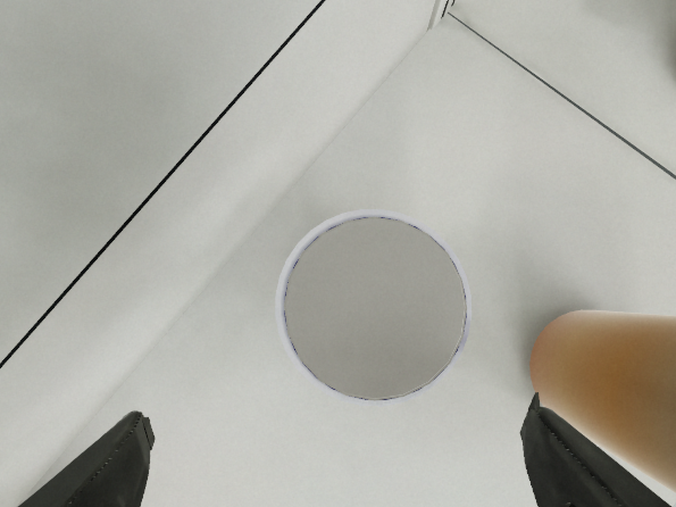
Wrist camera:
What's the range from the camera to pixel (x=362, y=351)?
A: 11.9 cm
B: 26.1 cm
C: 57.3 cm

A: 11.9 cm

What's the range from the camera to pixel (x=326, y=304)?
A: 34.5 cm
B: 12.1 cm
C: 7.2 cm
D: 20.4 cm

B: 12.1 cm

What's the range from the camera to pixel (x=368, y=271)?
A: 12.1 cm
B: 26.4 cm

A: 12.1 cm

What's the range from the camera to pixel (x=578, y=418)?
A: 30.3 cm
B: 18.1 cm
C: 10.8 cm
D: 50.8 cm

B: 18.1 cm

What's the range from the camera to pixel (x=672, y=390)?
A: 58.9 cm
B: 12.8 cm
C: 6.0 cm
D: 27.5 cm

B: 12.8 cm

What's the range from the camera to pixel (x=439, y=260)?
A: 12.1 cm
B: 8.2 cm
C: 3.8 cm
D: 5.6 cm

A: 12.1 cm

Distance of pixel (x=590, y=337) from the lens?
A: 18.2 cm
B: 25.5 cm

A: 18.2 cm

